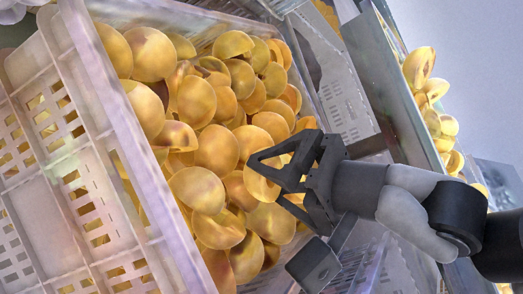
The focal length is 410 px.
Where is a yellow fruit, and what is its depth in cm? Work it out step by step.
Pixel: (201, 109)
Edge pixels: (196, 75), (196, 129)
Span in the image = 129 - 75 = 54 px
Real span ≈ 6.0 cm
Depth = focal length * real span / span in the image = 410 * 6.0 / 54 = 45.6 cm
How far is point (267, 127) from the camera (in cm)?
55.8
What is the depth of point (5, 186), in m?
0.409
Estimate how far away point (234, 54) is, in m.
0.552
